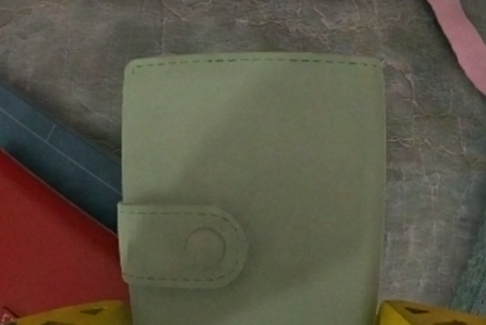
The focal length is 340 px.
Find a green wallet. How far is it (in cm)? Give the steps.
Location: (236, 196)
Edge pixels: (117, 226), (384, 226)
Apparent span = 384 − 117 = 267 px
True span ≈ 7.3 cm
Distance = focal length × true span ÷ apparent span = 340 × 7.3 ÷ 267 = 9.3 cm
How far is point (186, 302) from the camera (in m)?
0.090
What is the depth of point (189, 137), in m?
0.085
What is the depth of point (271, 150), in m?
0.085
